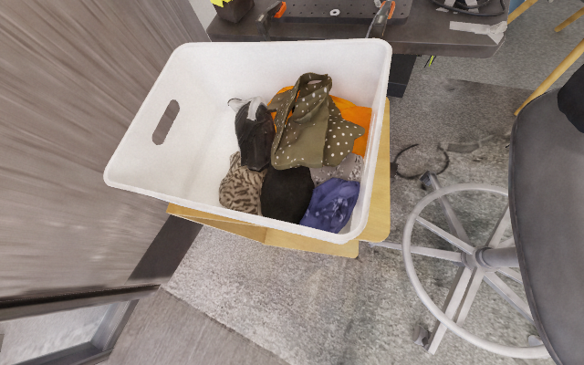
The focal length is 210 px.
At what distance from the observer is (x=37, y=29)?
428mm

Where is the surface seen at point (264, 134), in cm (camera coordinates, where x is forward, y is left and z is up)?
(40.5, 5.3, 9.1)

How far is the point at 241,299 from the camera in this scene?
1.000m

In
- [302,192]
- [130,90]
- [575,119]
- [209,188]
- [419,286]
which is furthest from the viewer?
[419,286]

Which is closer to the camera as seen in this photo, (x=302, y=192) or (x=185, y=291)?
(x=302, y=192)

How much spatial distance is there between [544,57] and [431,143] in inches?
32.32

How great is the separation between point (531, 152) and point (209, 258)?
1183mm

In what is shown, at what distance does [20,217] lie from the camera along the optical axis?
1.673 feet

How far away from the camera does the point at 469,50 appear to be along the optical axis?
0.374m

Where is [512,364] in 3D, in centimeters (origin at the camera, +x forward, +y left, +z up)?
(76.6, -78.8, -65.1)

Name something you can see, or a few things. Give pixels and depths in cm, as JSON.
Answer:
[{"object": "black sock", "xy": [251, 114], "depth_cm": 43.4}, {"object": "blue cloth", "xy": [336, 192], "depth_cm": 32.5}, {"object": "office chair", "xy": [544, 201], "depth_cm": 28.7}, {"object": "olive polka dot cloth", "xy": [308, 125], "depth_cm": 32.4}, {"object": "white plastic storage bin", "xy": [151, 168], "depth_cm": 39.4}]

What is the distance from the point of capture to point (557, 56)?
1160 millimetres

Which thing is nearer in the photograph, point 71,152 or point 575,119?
point 575,119

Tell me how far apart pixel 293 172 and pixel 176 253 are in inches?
38.19

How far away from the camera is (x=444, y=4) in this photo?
40.5 cm

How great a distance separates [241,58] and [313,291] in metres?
0.932

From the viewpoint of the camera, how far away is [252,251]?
42.19 inches

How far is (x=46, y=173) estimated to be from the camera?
1.707ft
